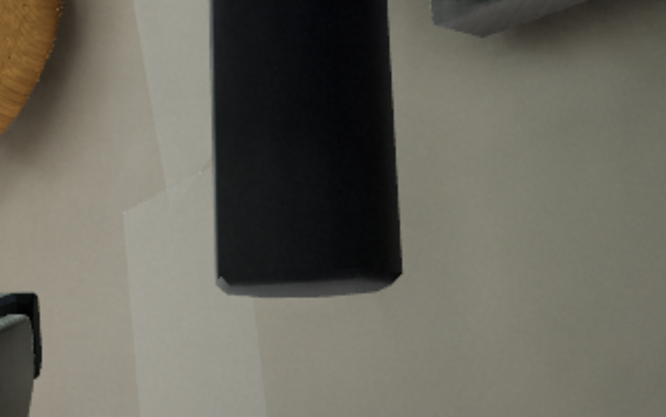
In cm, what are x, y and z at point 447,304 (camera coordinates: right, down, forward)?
(1.8, 1.5, 17.9)

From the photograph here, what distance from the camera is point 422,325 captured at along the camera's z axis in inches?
7.17

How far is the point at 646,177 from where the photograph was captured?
154 mm

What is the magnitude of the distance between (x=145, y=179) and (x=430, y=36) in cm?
8.8

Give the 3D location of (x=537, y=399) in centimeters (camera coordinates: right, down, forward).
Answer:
(2.9, 2.7, 16.4)

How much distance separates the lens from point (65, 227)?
0.902ft

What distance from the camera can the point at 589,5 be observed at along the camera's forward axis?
163 mm

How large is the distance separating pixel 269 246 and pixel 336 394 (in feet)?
0.35

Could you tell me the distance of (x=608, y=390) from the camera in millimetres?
156

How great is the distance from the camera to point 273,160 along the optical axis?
3.72 inches

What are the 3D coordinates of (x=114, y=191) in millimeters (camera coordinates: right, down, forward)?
(-51, -4, 259)

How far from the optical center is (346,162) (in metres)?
0.10

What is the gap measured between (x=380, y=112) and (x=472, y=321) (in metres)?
0.08

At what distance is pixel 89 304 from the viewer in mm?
263

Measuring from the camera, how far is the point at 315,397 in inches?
7.87
